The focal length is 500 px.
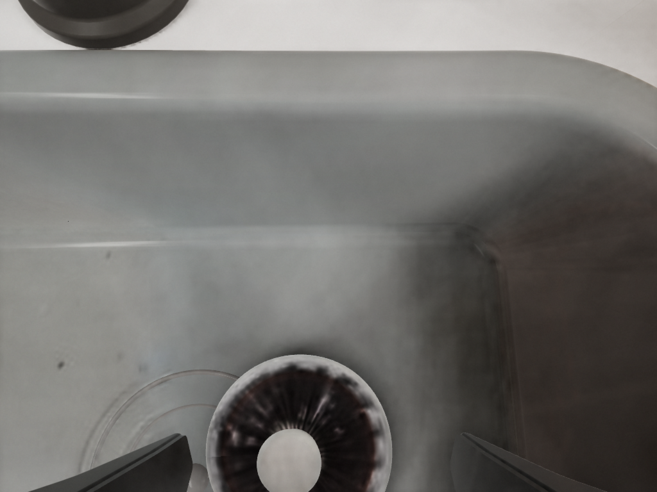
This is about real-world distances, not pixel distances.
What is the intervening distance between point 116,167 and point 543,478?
0.105 meters

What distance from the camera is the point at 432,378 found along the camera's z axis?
14.4 centimetres

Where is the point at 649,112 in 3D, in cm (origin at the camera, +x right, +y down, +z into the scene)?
(5.7, -2.4, 8.9)

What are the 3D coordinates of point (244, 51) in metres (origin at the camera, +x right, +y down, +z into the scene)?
(-0.016, -0.037, 0.095)

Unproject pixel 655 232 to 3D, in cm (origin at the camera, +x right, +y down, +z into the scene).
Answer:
(6.3, -0.3, 9.7)

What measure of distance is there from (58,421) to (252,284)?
66 millimetres

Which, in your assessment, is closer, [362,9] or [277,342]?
[362,9]

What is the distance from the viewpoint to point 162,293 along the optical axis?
152 mm

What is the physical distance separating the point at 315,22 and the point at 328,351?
0.290ft

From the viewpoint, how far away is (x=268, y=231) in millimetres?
154

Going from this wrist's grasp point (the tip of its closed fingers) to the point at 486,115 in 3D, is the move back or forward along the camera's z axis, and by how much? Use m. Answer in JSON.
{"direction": "back", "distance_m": 0.021}

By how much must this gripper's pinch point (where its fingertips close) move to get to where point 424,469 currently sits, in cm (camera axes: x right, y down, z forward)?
(2.8, 1.5, 2.2)

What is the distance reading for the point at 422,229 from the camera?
0.504 feet

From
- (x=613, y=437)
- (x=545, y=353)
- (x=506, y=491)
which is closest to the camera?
(x=506, y=491)

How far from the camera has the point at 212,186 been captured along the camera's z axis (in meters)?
0.126

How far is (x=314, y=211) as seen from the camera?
0.464ft

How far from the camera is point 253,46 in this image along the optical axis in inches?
3.96

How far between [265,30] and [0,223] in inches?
4.09

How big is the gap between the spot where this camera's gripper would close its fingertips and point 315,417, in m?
0.007

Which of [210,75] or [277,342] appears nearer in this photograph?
[210,75]

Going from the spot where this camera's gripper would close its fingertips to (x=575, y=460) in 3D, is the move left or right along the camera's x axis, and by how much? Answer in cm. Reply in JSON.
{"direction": "right", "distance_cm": 5.8}

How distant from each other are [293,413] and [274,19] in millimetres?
88

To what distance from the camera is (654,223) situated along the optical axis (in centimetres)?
9.6

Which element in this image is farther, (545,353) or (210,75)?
(545,353)

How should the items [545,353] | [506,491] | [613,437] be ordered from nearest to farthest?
[506,491], [613,437], [545,353]

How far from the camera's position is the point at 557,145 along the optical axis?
0.101 m

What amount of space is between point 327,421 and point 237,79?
7.9 cm
